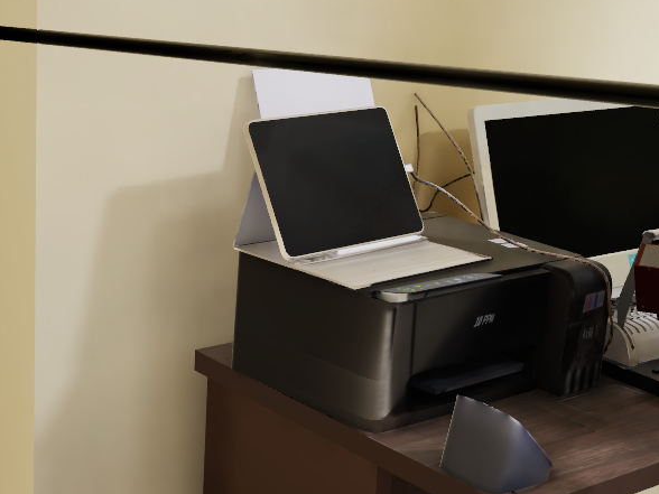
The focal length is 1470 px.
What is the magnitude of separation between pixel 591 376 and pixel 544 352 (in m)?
0.08

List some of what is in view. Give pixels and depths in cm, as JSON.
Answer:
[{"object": "dark wedge-shaped electronic gadget", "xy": [503, 465], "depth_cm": 162.6}, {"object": "black tablet", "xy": [299, 158], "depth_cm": 186.9}, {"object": "beige cable", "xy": [408, 167], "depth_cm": 200.0}]

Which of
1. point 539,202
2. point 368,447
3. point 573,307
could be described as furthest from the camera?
point 539,202

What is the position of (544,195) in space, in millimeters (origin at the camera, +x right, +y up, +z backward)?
(332, 80, -2288)

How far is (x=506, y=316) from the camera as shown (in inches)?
74.07

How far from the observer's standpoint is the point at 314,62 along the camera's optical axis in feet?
4.56

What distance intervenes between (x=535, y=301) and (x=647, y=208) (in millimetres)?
599

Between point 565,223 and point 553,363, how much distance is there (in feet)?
1.40

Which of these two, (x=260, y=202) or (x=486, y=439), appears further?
(x=260, y=202)

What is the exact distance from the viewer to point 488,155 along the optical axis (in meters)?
2.22

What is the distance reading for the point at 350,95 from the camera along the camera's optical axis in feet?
6.90

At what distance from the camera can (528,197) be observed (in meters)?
2.27

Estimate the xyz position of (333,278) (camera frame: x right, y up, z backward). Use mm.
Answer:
(5, -38, -1761)

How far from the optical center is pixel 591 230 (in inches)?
92.49

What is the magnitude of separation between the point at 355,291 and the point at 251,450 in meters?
0.33

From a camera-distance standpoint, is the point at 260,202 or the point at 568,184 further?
the point at 568,184

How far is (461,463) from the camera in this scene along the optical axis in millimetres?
1665

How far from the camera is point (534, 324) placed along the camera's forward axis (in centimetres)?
192.5
